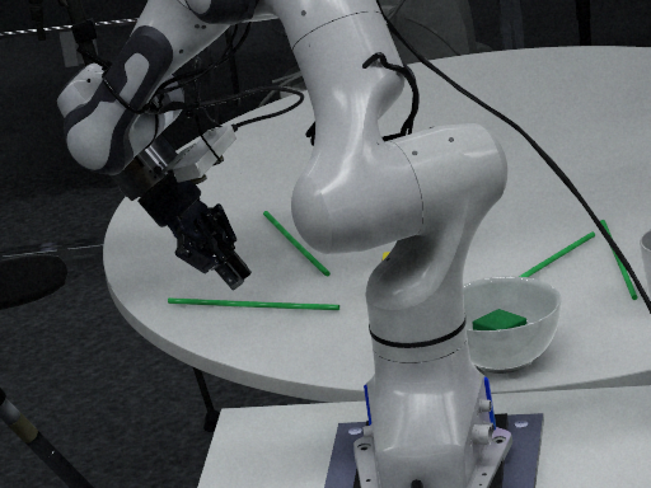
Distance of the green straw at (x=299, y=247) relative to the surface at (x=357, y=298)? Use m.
About 0.19 m
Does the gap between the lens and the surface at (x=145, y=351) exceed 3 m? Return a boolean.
True
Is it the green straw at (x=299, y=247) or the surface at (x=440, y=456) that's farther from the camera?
The green straw at (x=299, y=247)
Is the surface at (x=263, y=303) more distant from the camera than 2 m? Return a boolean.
True
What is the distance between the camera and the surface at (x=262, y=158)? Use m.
About 3.73 m
